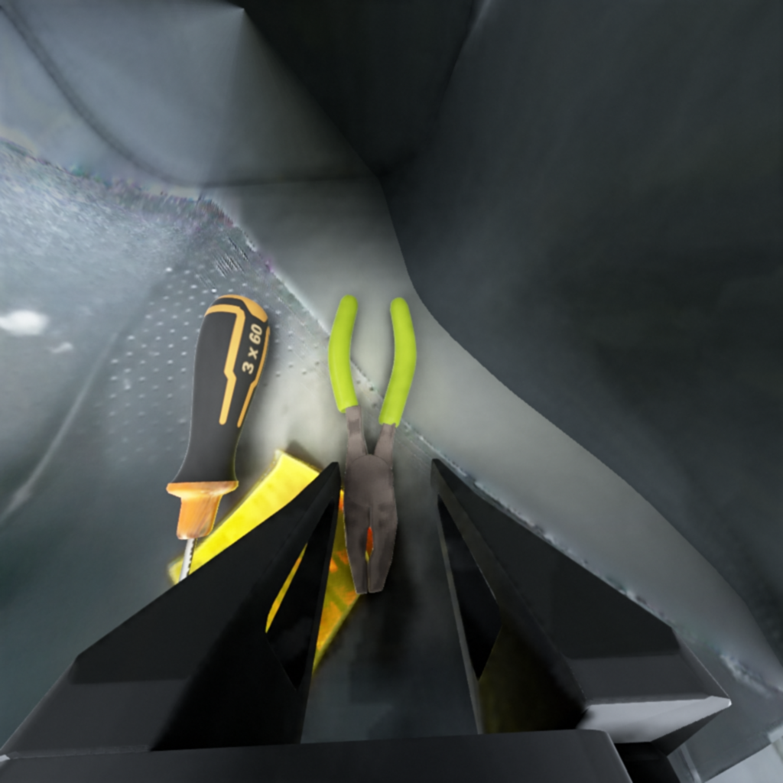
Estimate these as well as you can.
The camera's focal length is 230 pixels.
**Needed: the hand-frame displacement taking the fingertips to the spot at pixel (209, 19).
a. 10.2 centimetres left / 21.9 centimetres down / 14.1 centimetres forward
b. 10.2 centimetres left / 21.9 centimetres up / 14.1 centimetres forward
c. 10.2 centimetres right / 21.9 centimetres up / 14.1 centimetres forward
d. 10.2 centimetres right / 21.9 centimetres down / 14.1 centimetres forward**
b. 10.2 centimetres left / 21.9 centimetres up / 14.1 centimetres forward

**How far is the spot at pixel (40, 355) in front of your fingers, counting only the direction they point?
a. 8.1 centimetres
b. 27.1 centimetres
c. 14.8 centimetres
d. 4.4 centimetres**
d. 4.4 centimetres

**In this picture, the spot at pixel (114, 191) is left of the gripper or right?
a. left
b. right**
a. left

**Operator question: how far should I jog the arm left/right and up/down to center on the spot at pixel (40, 355)?
a. 18.4 centimetres right / 4.3 centimetres up
b. 18.4 centimetres right / 4.3 centimetres down
c. 18.4 centimetres left / 4.3 centimetres down
d. 18.4 centimetres left / 4.3 centimetres up**
d. 18.4 centimetres left / 4.3 centimetres up

**What's the approach distance from the fingertips to the spot at pixel (114, 191)?
a. 12.6 centimetres
b. 7.0 centimetres**
a. 12.6 centimetres

